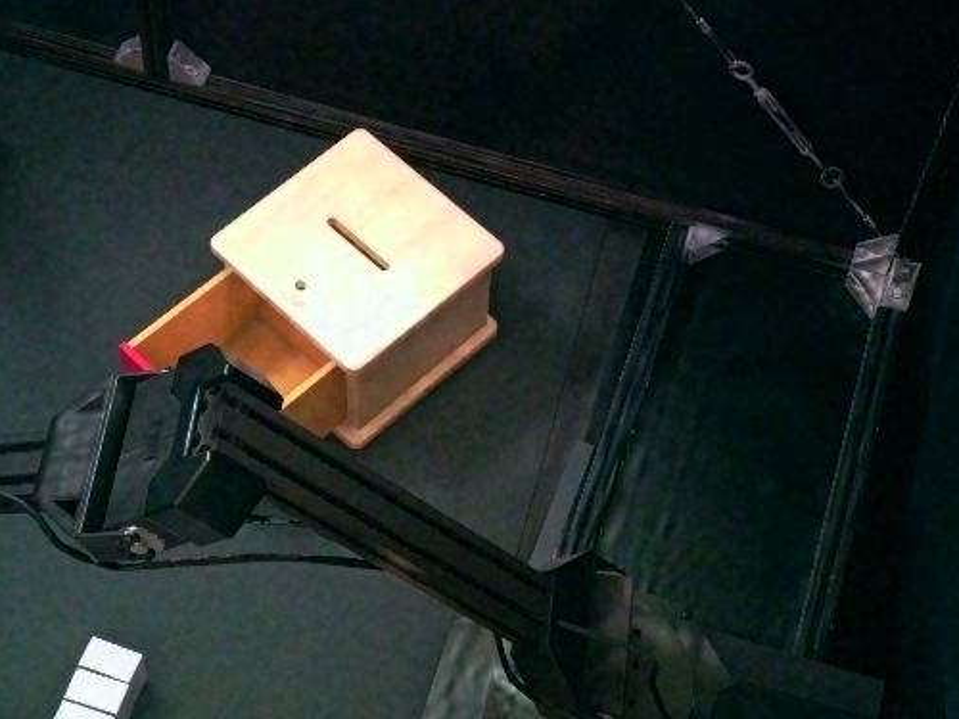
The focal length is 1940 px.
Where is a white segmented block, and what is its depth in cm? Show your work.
Position in the image: (114, 702)
Edge pixels: (69, 682), (133, 705)
Size in the image = √((133 - 69)² + (705 - 682)²) = 68 px
Real size ≈ 4.6 cm
Distance from the camera = focal length × real size / size in the image = 1940 × 4.6 / 68 = 131.2 cm
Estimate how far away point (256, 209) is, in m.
1.374
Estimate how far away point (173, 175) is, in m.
1.526
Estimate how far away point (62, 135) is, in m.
1.543
